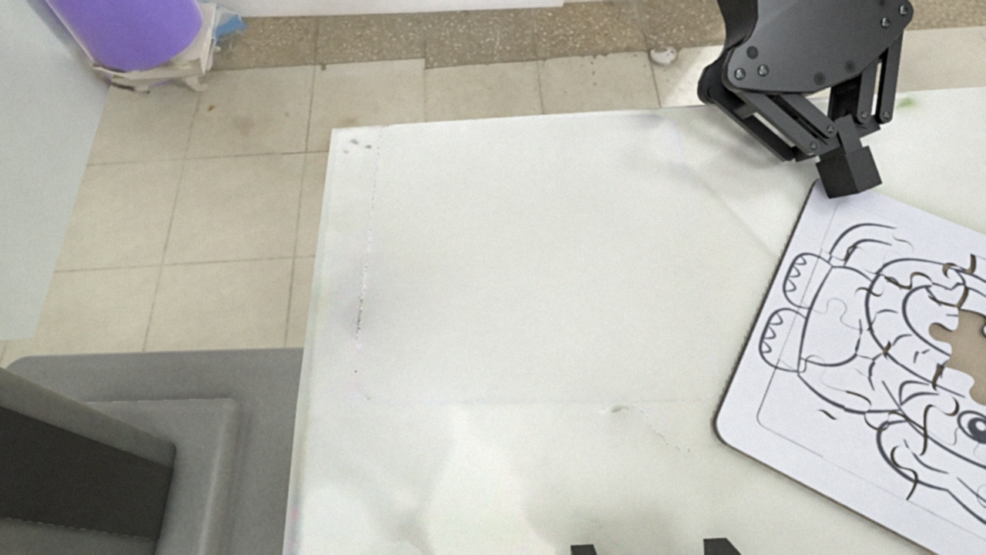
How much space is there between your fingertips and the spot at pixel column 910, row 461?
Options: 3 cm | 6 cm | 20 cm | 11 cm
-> 11 cm
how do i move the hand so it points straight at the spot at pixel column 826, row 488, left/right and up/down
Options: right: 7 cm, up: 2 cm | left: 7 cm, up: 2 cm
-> right: 7 cm, up: 2 cm
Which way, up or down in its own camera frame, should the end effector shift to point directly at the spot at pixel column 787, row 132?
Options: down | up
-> up
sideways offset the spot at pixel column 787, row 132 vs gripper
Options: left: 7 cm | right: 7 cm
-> right: 7 cm
